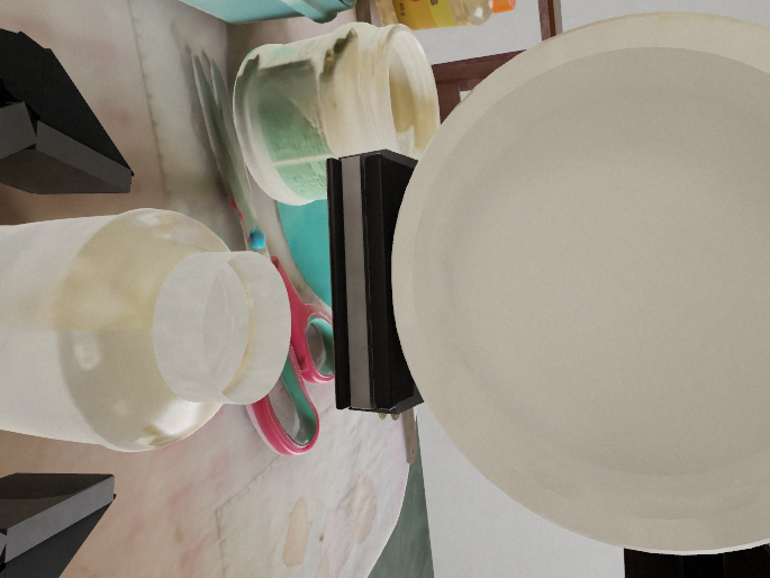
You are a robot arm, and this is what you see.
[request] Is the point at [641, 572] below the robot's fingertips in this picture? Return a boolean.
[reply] True.
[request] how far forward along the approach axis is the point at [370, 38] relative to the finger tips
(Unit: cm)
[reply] 9.8 centimetres or so.
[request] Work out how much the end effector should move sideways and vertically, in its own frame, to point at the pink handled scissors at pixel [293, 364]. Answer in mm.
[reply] Shift 22 millimetres to the right and 20 millimetres down.
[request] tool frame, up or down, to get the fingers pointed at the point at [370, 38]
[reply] To aim directly at the point at [370, 38], the end effector must shift, in its own frame, up.
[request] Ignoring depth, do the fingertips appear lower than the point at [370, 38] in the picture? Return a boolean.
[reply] True.
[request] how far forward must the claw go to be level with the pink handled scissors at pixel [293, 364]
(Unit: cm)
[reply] Roughly 14.9 centimetres.
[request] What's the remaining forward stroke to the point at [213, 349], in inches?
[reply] 0.6 inches.
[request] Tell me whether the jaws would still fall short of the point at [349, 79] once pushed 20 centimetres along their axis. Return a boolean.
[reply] false
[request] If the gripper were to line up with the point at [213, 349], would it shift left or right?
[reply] Easy: right.
